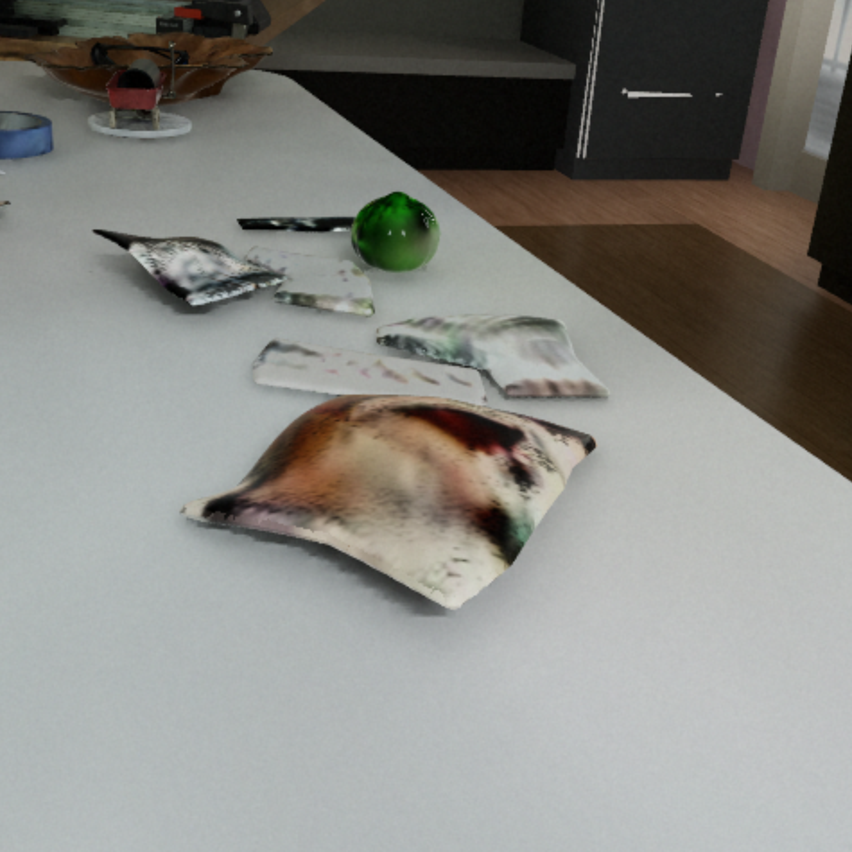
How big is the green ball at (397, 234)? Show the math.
Real size ≈ 6.2 cm
Edge pixels: (357, 214), (435, 254)
Size in the image = √((435 - 357)² + (254 - 214)²) = 88 px
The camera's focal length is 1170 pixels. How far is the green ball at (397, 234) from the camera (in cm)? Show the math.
Depth = focal length · real size / size in the image = 1170 · 6.2 / 88 = 82.4 cm
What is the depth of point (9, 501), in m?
0.51
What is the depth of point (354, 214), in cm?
97.5
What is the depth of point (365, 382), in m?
0.65
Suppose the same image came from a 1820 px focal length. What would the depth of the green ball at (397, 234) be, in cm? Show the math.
Depth = focal length · real size / size in the image = 1820 · 6.2 / 88 = 128.2 cm
